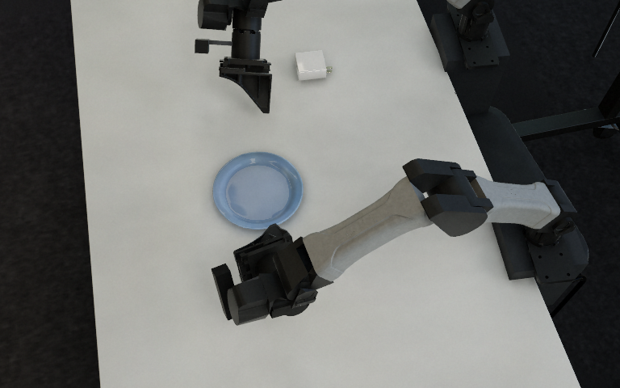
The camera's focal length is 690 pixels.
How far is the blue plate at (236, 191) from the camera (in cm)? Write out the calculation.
Physical span ≈ 17.6 cm
Edge pixels: (212, 190), (303, 190)
Span in the image = 303 − 212 = 91 px
Distance from the camera = focal length × physical span / span in the image = 690 × 17.6 / 91 = 133.5 cm
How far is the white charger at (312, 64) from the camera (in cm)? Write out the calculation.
Physical span ≈ 6.3 cm
Edge pixels: (296, 66), (325, 63)
Span in the image = √((325 − 296)² + (66 − 63)²) = 29 px
Distance from the camera = focal length × physical span / span in the image = 690 × 6.3 / 29 = 149.9 cm
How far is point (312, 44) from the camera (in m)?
1.56
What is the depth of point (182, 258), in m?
1.28
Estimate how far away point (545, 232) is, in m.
1.19
